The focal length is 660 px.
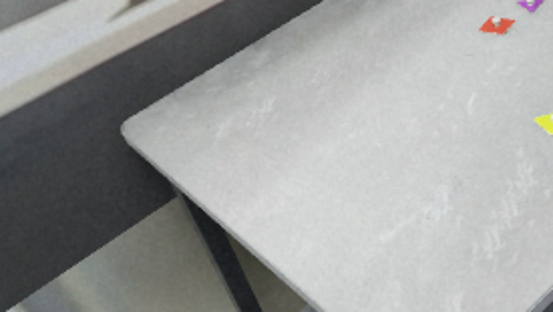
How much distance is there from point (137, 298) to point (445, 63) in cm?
72.5

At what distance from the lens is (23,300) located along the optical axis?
1.129 m

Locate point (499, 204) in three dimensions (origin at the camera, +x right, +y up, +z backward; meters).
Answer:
(0.250, -0.054, -0.722)

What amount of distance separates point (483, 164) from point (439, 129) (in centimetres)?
9.1

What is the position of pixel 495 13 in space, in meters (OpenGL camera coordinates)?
(0.347, 0.226, -1.030)

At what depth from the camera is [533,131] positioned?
797mm

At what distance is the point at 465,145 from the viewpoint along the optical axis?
812 mm

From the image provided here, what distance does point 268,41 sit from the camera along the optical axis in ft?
3.812

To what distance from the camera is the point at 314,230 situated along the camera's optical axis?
773mm

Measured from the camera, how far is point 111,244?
3.892 feet

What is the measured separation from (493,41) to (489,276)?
1.466ft

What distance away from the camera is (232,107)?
40.50 inches

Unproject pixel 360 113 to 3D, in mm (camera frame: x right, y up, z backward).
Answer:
(119, 59, -925)

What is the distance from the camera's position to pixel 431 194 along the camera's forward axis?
765mm

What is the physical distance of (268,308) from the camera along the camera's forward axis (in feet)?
4.944
